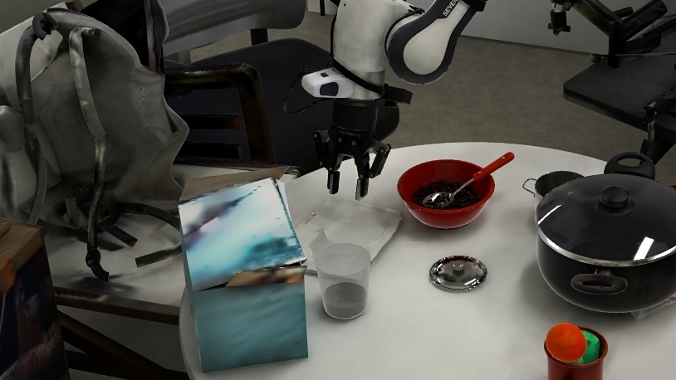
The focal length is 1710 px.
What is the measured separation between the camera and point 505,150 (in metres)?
3.044

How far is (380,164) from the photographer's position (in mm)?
2809

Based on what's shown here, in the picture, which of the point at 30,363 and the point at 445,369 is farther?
the point at 30,363

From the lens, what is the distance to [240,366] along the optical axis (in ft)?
8.460

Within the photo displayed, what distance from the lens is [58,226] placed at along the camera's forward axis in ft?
10.741

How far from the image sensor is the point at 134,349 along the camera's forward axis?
10.249ft

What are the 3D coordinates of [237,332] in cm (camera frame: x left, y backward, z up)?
(14.9, -254.0, -21.1)

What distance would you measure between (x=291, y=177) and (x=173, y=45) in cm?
68.3

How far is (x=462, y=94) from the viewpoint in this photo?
467.8 centimetres

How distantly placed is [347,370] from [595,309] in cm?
39.1

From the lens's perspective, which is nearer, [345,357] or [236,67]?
[345,357]

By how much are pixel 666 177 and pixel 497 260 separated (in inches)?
63.98

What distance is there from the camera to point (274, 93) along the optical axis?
3782mm

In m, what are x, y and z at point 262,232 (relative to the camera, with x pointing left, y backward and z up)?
(0.113, -2.559, -0.064)

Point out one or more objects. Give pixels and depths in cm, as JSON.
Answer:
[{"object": "translucent plastic cup", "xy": [345, 280], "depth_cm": 261.0}, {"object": "red handled spoon", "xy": [499, 164], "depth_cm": 287.2}, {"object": "blue cardboard box", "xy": [247, 215], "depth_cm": 260.4}]

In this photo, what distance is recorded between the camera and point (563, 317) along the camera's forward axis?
8.657 ft

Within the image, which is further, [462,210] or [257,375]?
[462,210]

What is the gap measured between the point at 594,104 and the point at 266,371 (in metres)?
0.850
